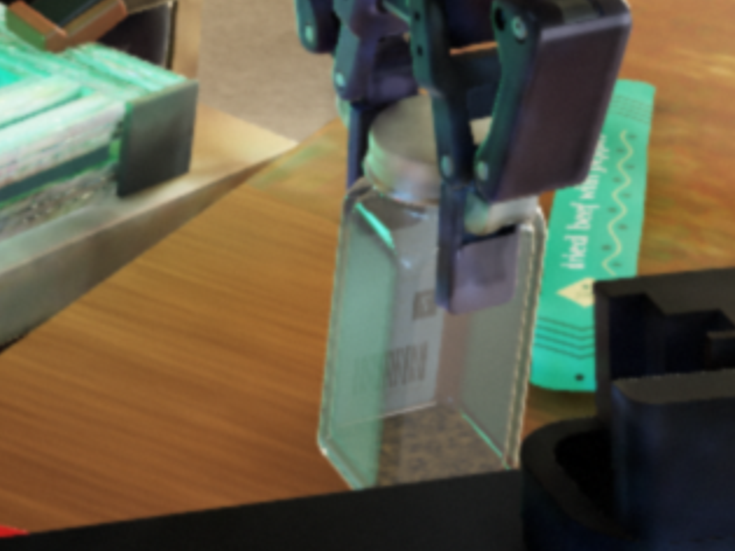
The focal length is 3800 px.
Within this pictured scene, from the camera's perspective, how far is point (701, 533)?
24.11 inches

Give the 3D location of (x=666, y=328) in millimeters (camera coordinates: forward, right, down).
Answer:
(628, 49, 9)

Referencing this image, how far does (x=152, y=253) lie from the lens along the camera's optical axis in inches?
53.21

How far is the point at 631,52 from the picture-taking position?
60.52 inches

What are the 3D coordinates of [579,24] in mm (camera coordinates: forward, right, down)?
(919, 51, -60)

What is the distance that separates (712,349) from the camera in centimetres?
62.1

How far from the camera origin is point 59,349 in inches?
50.46

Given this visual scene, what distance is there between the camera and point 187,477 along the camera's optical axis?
1.21 m

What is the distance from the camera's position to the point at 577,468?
645 mm

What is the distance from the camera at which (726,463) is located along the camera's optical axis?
608mm

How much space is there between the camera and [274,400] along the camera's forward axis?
125.5cm

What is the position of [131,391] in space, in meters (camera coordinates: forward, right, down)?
(1.257, -0.078, 0.038)
